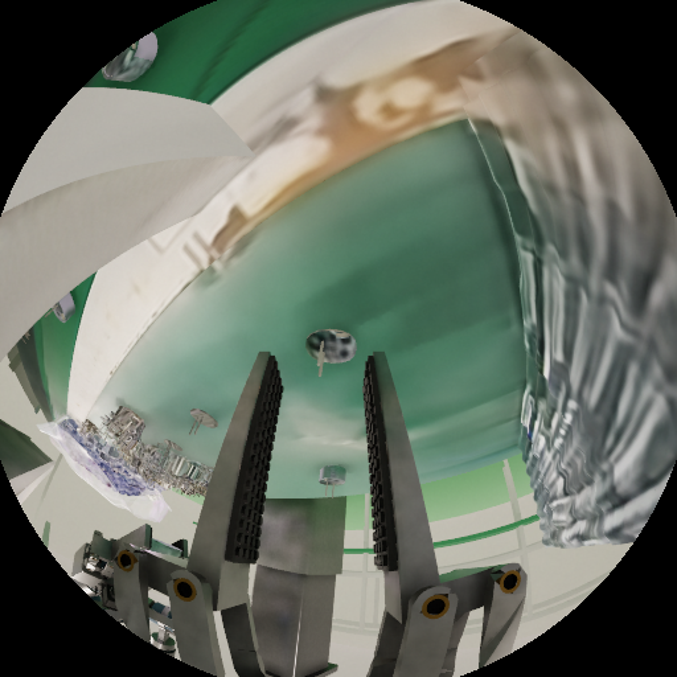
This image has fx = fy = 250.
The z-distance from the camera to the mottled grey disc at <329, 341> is 11.3 centimetres.
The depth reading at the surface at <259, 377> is 8.2 centimetres.
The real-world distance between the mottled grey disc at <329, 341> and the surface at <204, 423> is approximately 14.5 centimetres.
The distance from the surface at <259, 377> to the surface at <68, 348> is 26.7 centimetres.
